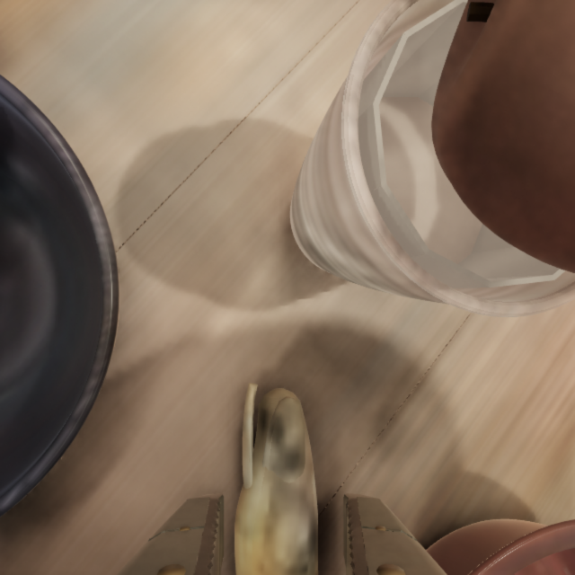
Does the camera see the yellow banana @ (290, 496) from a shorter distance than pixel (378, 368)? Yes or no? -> yes
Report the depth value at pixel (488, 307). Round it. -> 0.10 m
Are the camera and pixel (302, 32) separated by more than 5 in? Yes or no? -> yes
